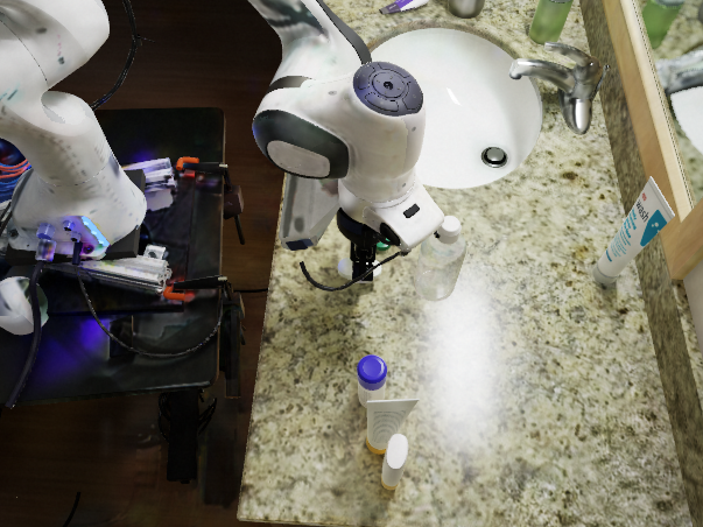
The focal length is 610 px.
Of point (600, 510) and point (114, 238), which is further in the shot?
point (114, 238)

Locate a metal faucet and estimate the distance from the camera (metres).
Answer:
(575, 117), 1.080 metres

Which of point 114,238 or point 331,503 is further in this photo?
point 114,238

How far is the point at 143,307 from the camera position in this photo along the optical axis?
1.00 meters

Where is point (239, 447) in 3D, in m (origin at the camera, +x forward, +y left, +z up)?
(1.637, 0.300, -0.492)

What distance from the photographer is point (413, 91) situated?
0.59 metres

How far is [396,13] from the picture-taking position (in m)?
1.24

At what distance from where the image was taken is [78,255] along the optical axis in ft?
3.19

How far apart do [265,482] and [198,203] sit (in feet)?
1.83

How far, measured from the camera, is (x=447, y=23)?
124.1 cm

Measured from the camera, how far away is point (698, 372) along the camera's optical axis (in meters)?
0.77

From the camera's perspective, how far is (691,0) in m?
0.85

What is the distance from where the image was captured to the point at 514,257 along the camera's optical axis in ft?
3.11

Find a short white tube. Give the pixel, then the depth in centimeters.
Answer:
(393, 468), 66.5 centimeters

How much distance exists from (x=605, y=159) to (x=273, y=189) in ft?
4.10

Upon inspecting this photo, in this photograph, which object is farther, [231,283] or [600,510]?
[231,283]

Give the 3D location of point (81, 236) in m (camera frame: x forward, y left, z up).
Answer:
(0.967, 0.428, 0.043)

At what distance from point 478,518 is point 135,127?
3.129 feet

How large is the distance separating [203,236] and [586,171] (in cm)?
67.1
